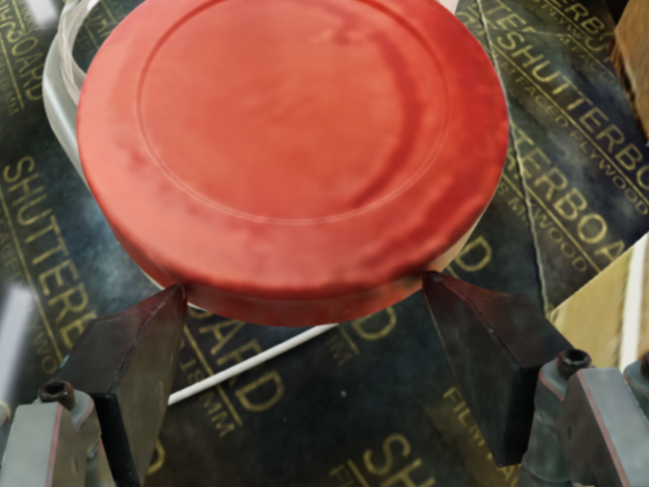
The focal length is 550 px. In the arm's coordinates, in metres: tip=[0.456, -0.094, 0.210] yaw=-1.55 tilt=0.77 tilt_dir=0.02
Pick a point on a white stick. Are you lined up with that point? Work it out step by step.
White stick: pixel (233, 372)
Where the gripper would land if lowered straight down: (305, 413)
Error right in the image ≈ -0.046 m
Error up in the image ≈ 0.029 m
Image right, in the arm's axes = (cos(yaw), sin(yaw)) = (cos(-1.55), sin(-1.55)) = (0.021, -1.000)
Image up, in the arm's axes = (-sin(yaw), cos(yaw)) = (1.000, 0.021)
Move = error right * image right + error up * image up = -0.046 * (0.021, -1.000) + 0.029 * (1.000, 0.021) = (0.028, 0.047) m
Goal = tip + move = (0.456, -0.094) + (0.028, 0.047) = (0.484, -0.047) m
Distance to move = sqrt(0.028^2 + 0.047^2) = 0.055 m
Lined up (within 0.02 m)? 0.055 >= 0.02, so no
